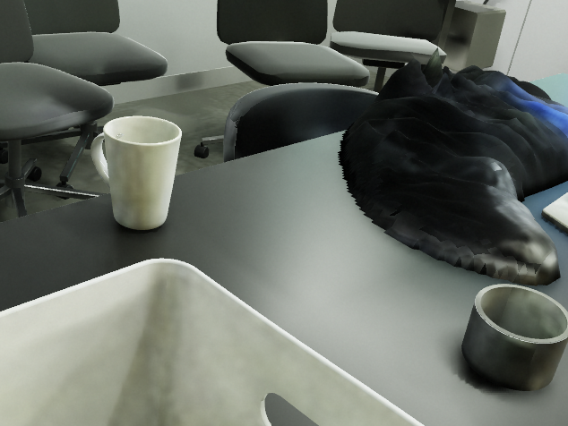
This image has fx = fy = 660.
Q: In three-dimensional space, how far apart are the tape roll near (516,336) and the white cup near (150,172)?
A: 386 millimetres.
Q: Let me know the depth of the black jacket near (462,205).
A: 798 millimetres.
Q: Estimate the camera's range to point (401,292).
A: 694 millimetres.
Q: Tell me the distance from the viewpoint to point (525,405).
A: 564 millimetres.
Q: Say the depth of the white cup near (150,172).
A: 687 millimetres.
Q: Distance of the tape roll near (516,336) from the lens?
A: 558 millimetres.
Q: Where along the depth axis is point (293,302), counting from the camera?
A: 650 millimetres.
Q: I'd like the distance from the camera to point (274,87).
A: 1130 millimetres.
